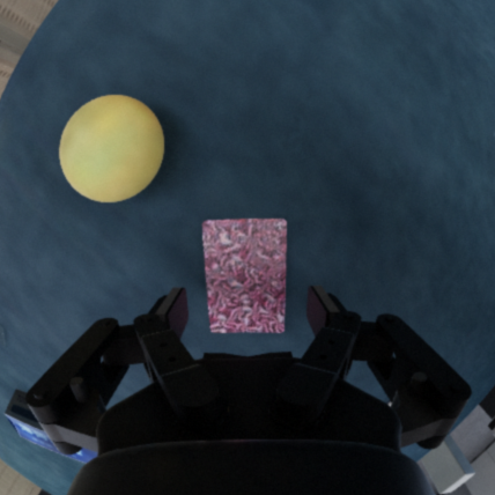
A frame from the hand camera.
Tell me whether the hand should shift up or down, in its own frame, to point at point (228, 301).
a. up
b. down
b.

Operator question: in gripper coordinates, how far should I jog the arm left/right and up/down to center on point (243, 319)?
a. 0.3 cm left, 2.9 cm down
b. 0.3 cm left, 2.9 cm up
a.

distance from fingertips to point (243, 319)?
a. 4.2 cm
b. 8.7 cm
a.

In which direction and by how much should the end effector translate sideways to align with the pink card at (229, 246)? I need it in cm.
1.2 cm left

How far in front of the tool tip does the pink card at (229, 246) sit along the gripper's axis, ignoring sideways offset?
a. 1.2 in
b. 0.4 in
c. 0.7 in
a.

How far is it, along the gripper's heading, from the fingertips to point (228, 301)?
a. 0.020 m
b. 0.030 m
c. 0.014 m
b.

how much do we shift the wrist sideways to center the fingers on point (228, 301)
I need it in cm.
1.3 cm left

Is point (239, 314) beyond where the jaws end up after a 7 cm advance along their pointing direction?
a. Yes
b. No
b.

